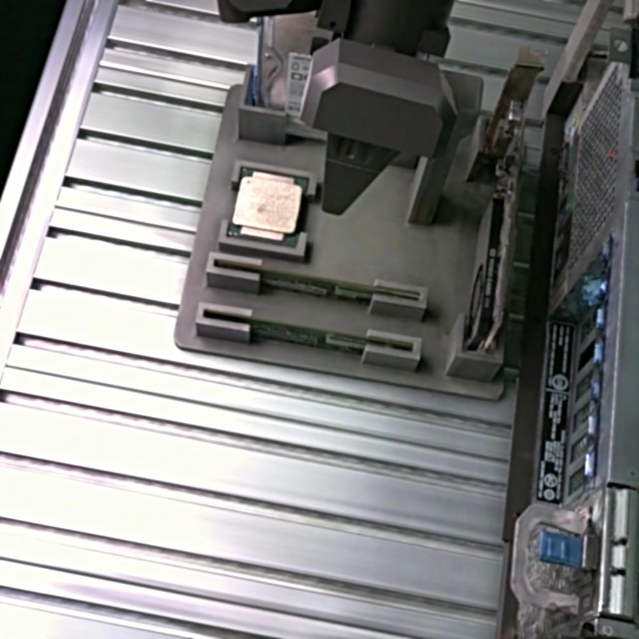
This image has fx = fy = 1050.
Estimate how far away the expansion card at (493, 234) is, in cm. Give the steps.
Real span ≈ 18.1 cm
Edge pixels: (475, 351), (521, 64)
Apparent span = √((521 − 475)² + (351 − 64)²) = 291 px
Distance = focal length × real span / apparent span = 1050 × 18.1 / 291 = 65.3 cm
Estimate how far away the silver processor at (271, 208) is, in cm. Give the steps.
Real span ≈ 4.4 cm
Edge pixels: (235, 201), (300, 214)
Apparent span = √((300 − 235)² + (214 − 201)²) = 66 px
Distance = focal length × real span / apparent span = 1050 × 4.4 / 66 = 70.0 cm
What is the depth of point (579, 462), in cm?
63.3
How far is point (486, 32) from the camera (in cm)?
81.1
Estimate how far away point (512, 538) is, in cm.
64.3
